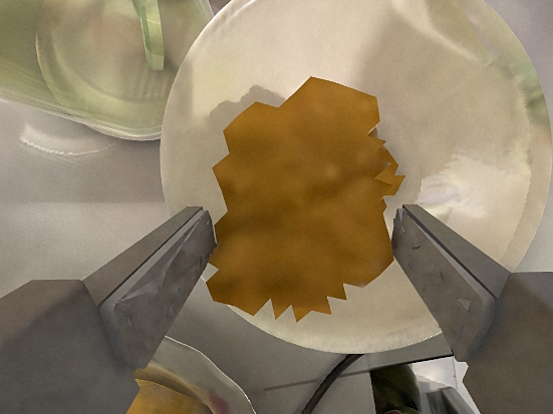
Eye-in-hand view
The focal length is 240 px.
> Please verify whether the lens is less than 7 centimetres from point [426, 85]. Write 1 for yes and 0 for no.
0
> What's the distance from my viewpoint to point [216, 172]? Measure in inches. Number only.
3
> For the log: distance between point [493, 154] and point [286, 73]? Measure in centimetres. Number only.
11
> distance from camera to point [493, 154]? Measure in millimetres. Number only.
99
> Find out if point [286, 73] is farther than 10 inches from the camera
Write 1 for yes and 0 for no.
0
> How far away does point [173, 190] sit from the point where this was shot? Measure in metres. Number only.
0.11
